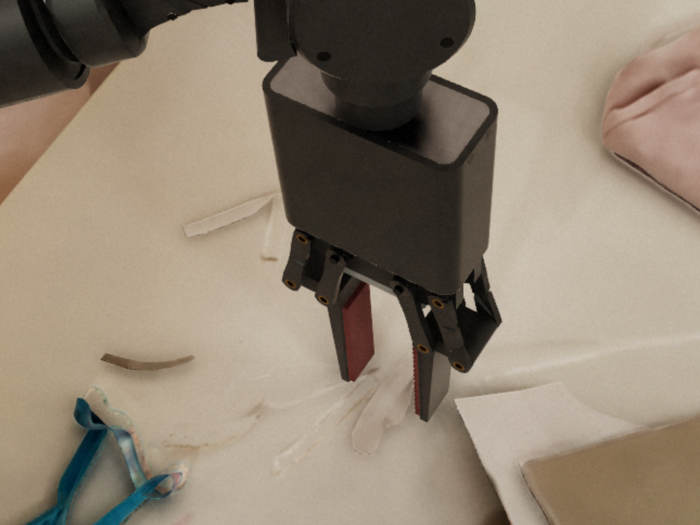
Which sits in front relative to the camera, point (24, 23) or the white sheet seen at (513, 436)? Answer: Point (24, 23).
What distance separates point (18, 79) from the camera? Roughly is fine. Answer: 0.56 m.
For this photo, is point (588, 513) or point (129, 31) closer to the camera? Answer: Point (129, 31).
From where this photo was taken, how far away is point (154, 363)? Roughly is fine. Answer: 0.90 m.
So how far away from us is point (74, 482) in this picture? Roughly is fine. Answer: 0.86 m.
What's the camera's distance to point (458, 315)? Roughly is fine. Answer: 0.80 m.
how far is it point (129, 31) to the white sheet seen at (513, 436)
Roughly is fine. Answer: 0.37 m.
How far apart are point (154, 363) and point (24, 23) in real space, point to point? Roughly is fine. Answer: 0.37 m.
